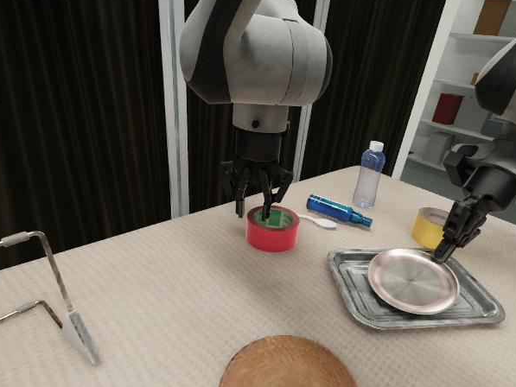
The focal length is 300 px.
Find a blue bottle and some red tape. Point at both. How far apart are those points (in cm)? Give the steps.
Blue bottle: at (344, 216), depth: about 67.7 cm
Red tape: at (267, 231), depth: about 54.2 cm
Difference in the image plane: about 16.2 cm
Depth difference = 67.7 - 54.2 = 13.5 cm
Total distance = sqrt(difference in the image plane^2 + depth difference^2) = sqrt(16.2^2 + 13.5^2) = 21.1 cm
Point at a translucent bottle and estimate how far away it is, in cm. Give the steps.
Location: (360, 194)
Edge pixels: (362, 207), (375, 151)
Size in the image = sqrt((375 - 362)^2 + (207 - 151)^2) = 57 px
Physical size: about 14.3 cm
Depth = focal length * physical size / size in the image = 300 * 14.3 / 57 = 75.3 cm
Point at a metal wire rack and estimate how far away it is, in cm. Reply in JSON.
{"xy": [71, 329], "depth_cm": 33.3}
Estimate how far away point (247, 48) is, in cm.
31.7
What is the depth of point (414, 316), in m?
0.47
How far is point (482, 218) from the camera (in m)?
0.52
